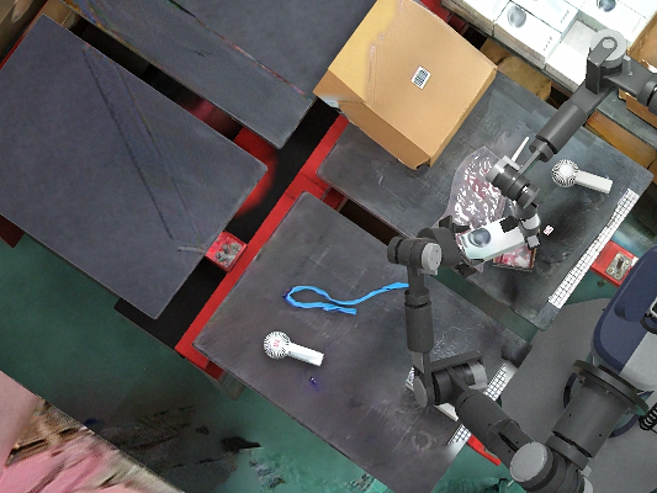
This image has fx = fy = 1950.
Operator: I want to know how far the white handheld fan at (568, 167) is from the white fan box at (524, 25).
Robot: 0.34 metres
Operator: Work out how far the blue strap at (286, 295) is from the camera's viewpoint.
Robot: 4.50 metres
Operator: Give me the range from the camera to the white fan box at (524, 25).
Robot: 4.48 metres
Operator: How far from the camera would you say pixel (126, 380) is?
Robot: 5.34 metres
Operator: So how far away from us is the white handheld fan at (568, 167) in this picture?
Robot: 4.49 metres
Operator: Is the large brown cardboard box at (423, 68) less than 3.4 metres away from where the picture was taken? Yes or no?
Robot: No
